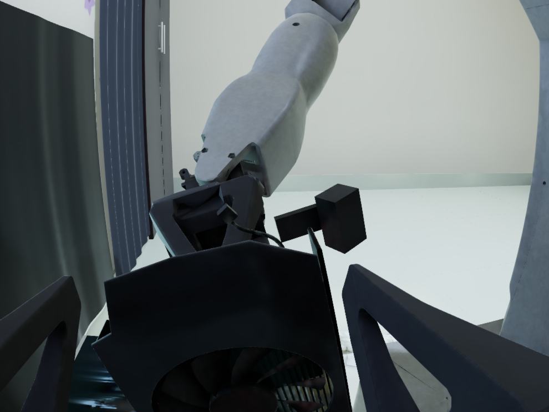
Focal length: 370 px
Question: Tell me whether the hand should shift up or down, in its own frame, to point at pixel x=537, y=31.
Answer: Up.

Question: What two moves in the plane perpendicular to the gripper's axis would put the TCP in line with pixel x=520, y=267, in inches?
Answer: 12.4 inches to the right; 5.4 inches down.

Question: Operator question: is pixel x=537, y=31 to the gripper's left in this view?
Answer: No.

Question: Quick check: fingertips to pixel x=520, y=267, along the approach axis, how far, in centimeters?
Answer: 11.4 centimeters.

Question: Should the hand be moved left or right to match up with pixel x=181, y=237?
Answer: Left.

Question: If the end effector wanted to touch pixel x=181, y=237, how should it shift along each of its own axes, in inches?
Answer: 0.6 inches to the left; 1.3 inches down; 2.8 inches forward.

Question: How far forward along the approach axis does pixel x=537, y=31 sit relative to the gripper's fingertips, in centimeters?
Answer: 18.4 centimeters.

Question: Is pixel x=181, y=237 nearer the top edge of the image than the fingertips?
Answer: Yes.

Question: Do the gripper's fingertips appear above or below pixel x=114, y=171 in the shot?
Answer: Below.

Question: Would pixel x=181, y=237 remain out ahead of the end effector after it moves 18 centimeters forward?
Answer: No.

